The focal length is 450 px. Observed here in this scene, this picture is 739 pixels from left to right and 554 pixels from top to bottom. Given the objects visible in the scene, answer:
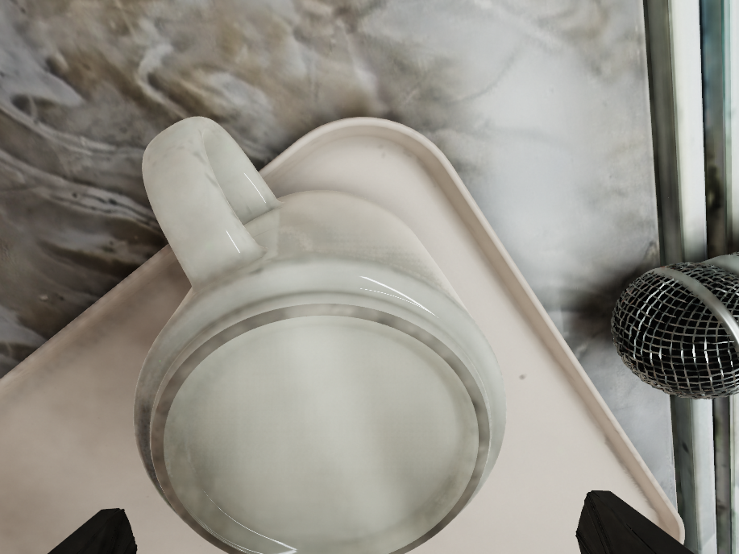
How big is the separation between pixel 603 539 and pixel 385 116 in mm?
130

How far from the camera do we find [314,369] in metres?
0.092

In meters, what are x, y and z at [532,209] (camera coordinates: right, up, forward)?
(0.061, 0.025, 0.169)

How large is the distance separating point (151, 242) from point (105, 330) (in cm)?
3.9

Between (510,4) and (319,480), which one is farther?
(510,4)

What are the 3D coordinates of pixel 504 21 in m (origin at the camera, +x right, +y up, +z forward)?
(0.043, 0.082, 0.146)

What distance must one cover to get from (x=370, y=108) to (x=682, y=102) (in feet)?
0.363

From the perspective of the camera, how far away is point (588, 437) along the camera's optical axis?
0.672 feet

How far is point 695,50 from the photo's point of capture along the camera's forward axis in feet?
0.509

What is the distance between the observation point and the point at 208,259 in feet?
0.294

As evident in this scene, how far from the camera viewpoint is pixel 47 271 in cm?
16.1

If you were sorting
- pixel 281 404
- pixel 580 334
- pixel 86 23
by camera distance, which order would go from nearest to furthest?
1. pixel 281 404
2. pixel 86 23
3. pixel 580 334

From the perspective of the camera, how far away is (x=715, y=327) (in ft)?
0.471

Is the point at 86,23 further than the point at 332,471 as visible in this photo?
Yes

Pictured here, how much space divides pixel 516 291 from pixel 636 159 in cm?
6.4

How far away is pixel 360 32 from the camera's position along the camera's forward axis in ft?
0.468

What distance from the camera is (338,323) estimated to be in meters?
0.086
